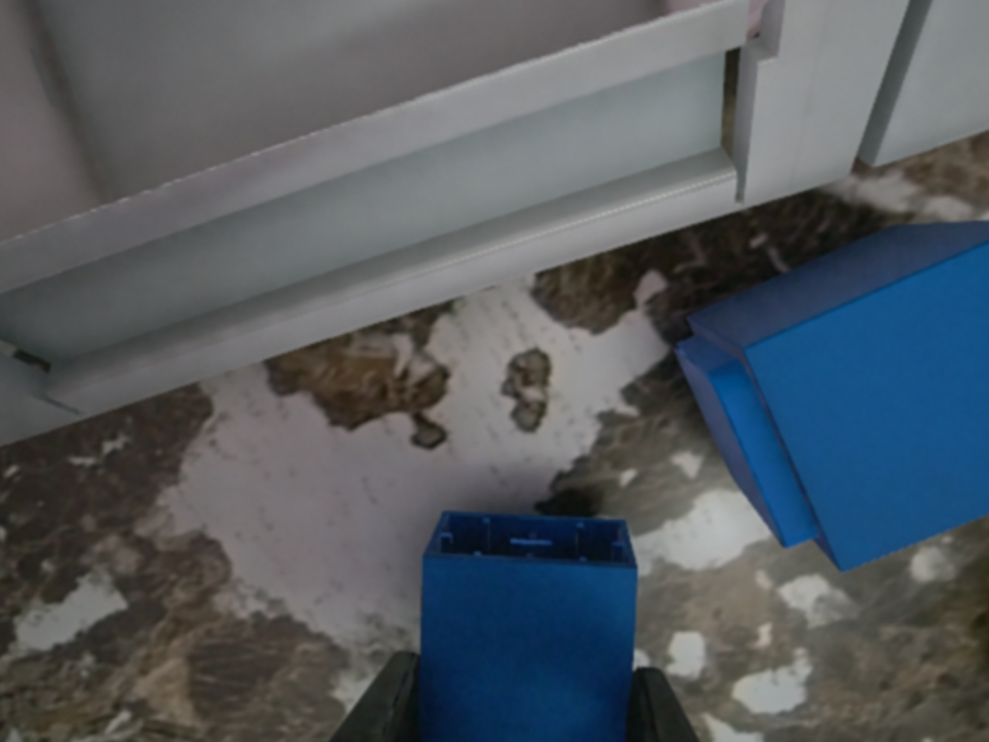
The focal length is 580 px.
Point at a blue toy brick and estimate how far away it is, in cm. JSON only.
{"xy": [879, 425], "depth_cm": 7.1}
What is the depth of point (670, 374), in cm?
10.3
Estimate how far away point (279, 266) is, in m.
0.069
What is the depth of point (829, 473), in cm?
7.2
